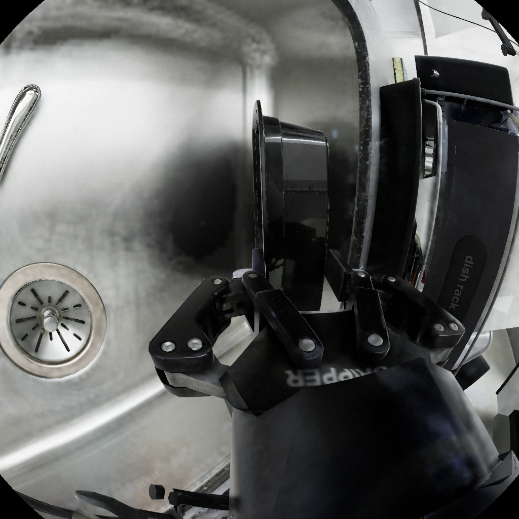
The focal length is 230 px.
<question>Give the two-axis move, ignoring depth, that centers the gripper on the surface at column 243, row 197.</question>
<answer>left: 4.2 cm; up: 2.4 cm</answer>
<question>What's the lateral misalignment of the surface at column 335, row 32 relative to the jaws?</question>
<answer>right: 5.3 cm</answer>
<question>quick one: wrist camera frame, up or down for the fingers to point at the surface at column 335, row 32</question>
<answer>up</answer>
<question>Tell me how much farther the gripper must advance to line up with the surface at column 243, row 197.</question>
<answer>12.9 cm</answer>
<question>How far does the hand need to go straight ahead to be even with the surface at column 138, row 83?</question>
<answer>4.0 cm</answer>
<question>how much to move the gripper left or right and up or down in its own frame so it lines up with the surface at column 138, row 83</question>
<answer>left: 12.9 cm; up: 15.1 cm</answer>
